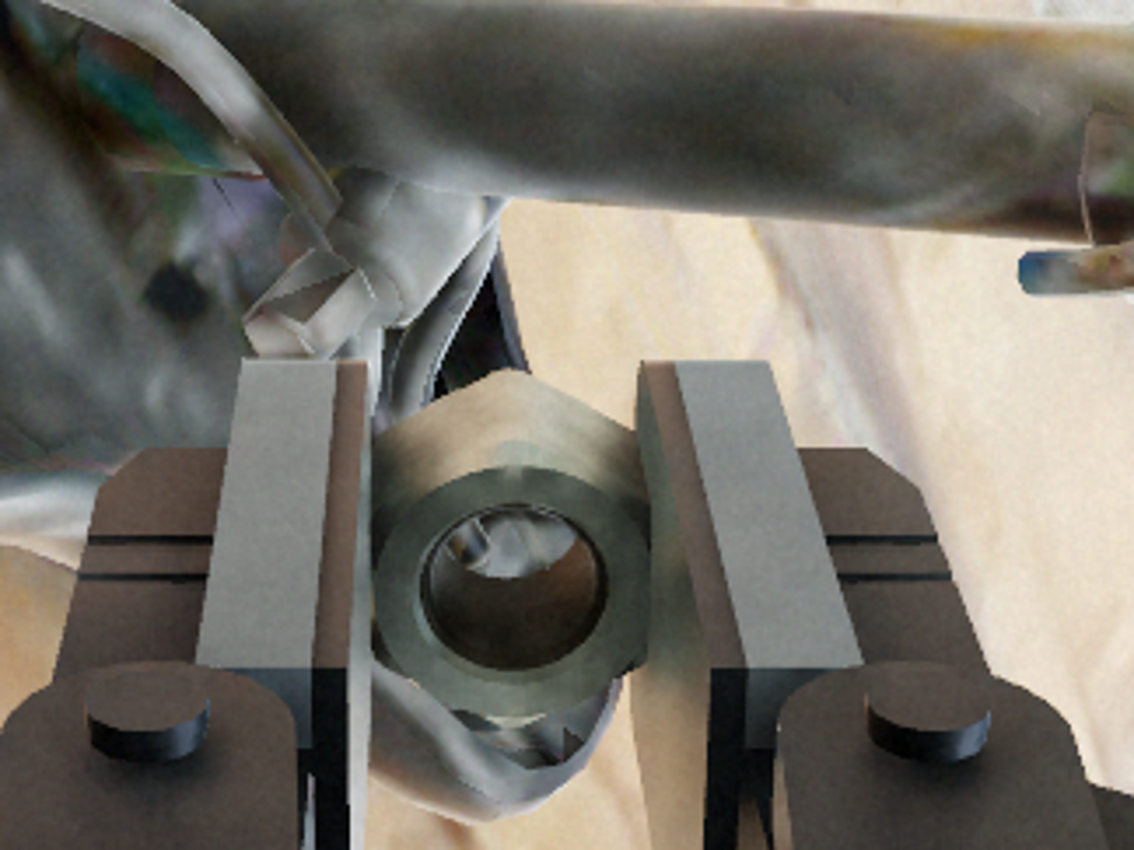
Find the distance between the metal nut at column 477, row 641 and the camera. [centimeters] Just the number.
16.5

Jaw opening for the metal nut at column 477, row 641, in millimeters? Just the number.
14

